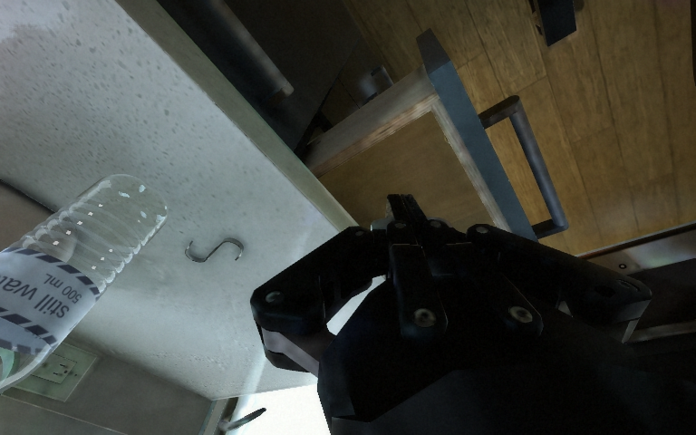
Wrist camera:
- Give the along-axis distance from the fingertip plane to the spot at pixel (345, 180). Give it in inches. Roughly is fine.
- 9 inches
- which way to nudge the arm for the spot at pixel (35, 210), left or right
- left
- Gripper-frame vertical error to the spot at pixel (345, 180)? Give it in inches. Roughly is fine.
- down: 3 inches
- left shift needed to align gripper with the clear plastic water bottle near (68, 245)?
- yes
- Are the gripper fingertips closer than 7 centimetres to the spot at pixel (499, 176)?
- no
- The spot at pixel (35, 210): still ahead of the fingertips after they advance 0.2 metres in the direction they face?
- no
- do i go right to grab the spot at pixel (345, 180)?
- no
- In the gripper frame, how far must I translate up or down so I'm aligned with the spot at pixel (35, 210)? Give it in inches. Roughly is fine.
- down: 2 inches
